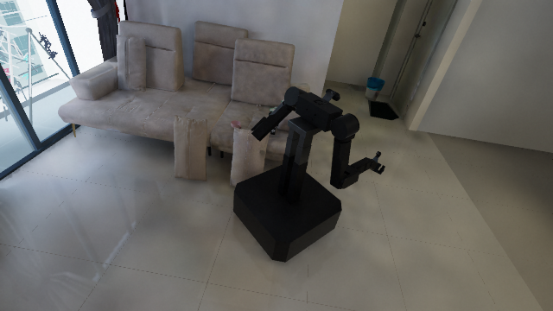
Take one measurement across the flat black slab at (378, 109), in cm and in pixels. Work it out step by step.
Actual span: about 39.0 cm
Opposite edges: (369, 108), (395, 112)
Span in pixels = sqrt((395 - 369)^2 + (112 - 108)^2) = 26 px
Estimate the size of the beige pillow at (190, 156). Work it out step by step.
Actual span: about 50.7 cm
Opposite edges: (190, 118), (190, 179)
Span in pixels = 179 - 118 = 61 px
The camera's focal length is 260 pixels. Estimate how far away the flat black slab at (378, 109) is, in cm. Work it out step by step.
Depth = focal length * actual span / span in pixels = 260 * 39.0 / 26 = 390.0 cm
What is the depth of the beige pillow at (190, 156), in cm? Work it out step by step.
Depth = focal length * actual span / span in pixels = 260 * 50.7 / 61 = 216.1 cm
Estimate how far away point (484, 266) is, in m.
1.887
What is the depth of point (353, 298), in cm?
159.5
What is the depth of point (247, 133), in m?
2.079
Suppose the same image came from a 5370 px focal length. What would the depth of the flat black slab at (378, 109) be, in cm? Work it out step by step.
Depth = focal length * actual span / span in pixels = 5370 * 39.0 / 26 = 8055.0 cm
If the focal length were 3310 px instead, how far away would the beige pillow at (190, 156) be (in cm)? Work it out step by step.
Depth = focal length * actual span / span in pixels = 3310 * 50.7 / 61 = 2751.1 cm
